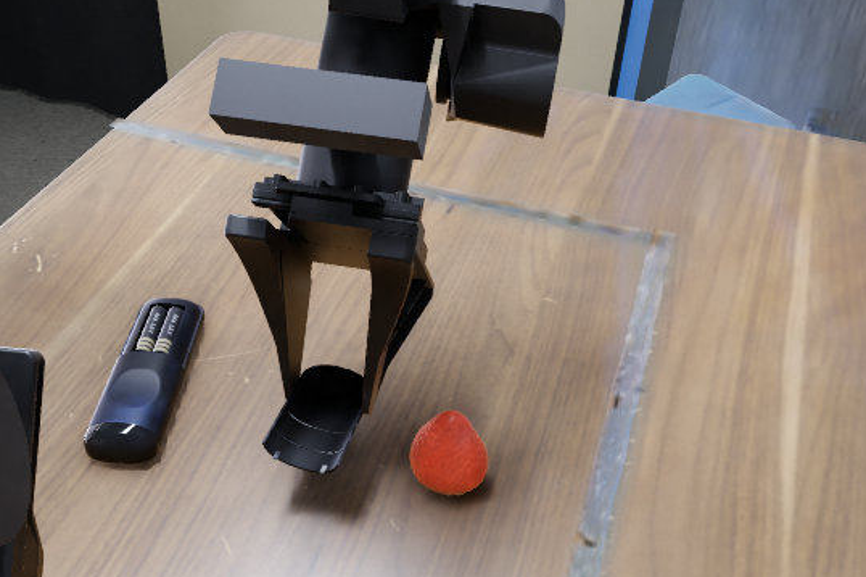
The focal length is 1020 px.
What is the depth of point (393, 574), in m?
0.52
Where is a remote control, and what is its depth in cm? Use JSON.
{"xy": [123, 429], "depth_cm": 56.3}
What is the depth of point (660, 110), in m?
0.91
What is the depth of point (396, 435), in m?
0.59
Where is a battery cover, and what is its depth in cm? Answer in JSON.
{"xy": [321, 434], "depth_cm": 54.5}
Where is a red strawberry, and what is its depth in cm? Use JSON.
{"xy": [441, 463], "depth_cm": 54.1}
